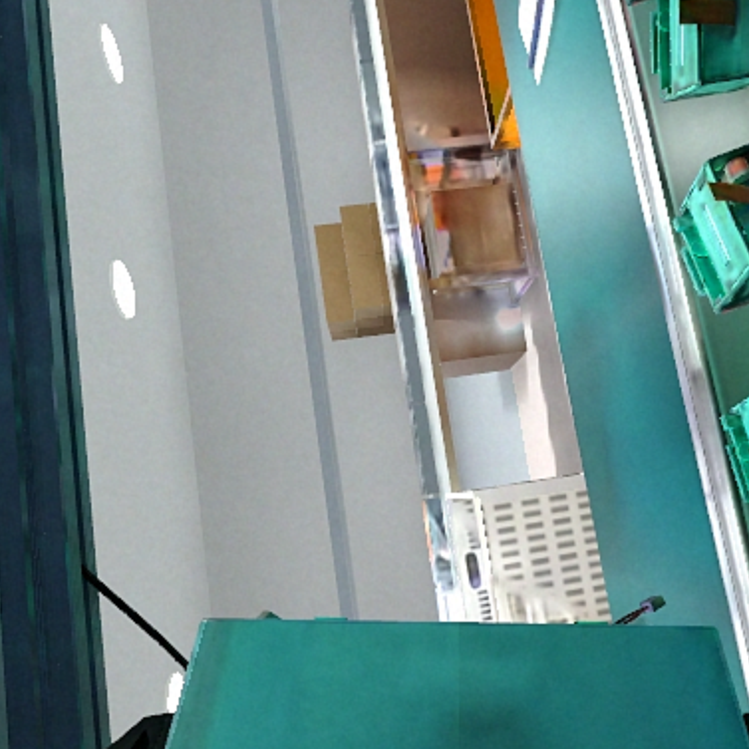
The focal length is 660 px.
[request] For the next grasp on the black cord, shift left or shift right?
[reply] left
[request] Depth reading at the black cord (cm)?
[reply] 40.9
